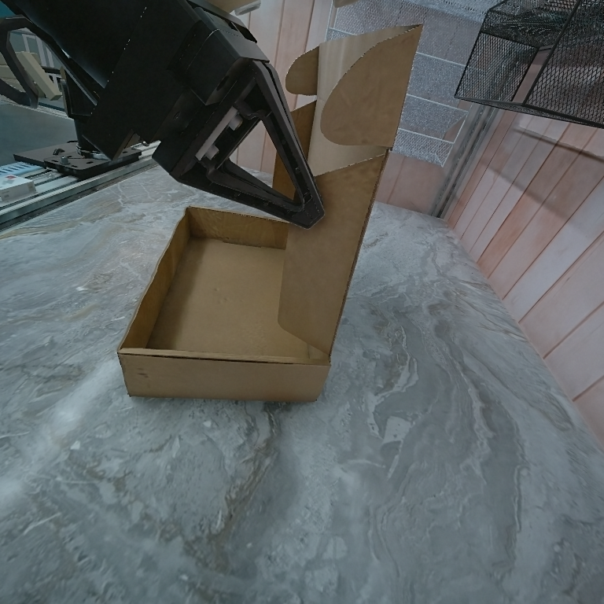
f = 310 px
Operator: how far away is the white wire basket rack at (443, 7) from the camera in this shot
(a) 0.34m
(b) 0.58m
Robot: (b) 0.58m
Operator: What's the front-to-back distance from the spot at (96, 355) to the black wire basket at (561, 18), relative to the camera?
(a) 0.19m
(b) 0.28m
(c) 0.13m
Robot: (c) 0.13m
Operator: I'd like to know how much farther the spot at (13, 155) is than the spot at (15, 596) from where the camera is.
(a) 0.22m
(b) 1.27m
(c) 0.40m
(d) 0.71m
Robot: (c) 0.40m
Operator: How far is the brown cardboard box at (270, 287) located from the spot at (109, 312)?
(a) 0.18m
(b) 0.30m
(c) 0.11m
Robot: (a) 0.18m
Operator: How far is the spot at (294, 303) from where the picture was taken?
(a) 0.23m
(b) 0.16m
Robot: (a) 0.23m
